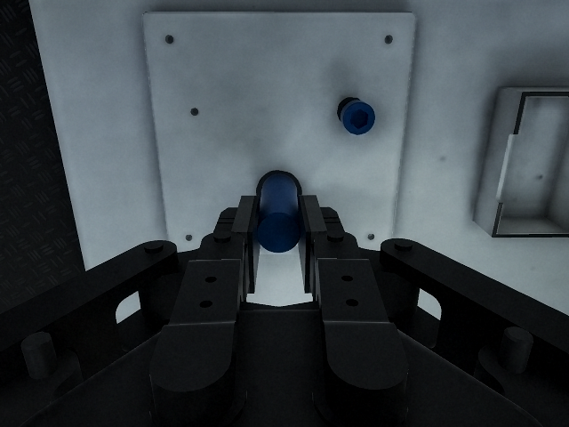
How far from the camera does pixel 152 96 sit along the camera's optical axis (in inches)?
6.89

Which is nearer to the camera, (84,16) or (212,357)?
(212,357)

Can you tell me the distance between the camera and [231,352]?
0.062 m

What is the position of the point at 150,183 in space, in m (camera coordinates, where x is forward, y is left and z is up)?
(0.199, 0.066, 0.015)

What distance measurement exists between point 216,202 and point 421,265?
0.377ft

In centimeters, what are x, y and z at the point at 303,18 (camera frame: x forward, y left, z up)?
(16.4, -0.8, 7.9)

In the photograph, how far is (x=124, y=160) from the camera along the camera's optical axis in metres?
0.194

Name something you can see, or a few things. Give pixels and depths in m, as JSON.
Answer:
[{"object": "small blue fastener", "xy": [357, 120], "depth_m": 0.166}, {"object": "blue peg", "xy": [284, 237], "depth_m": 0.146}]

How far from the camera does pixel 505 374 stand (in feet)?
0.256

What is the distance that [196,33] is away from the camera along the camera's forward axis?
166 mm

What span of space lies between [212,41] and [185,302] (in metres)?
0.125

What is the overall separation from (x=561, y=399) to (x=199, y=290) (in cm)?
7.0

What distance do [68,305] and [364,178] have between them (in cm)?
13.8

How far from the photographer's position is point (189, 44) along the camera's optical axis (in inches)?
6.59

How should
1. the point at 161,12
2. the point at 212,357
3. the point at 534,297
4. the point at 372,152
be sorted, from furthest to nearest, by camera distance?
1. the point at 534,297
2. the point at 372,152
3. the point at 161,12
4. the point at 212,357

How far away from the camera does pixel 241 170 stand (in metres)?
0.188

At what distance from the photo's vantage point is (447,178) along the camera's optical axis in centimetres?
20.0

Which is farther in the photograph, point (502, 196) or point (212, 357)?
point (502, 196)
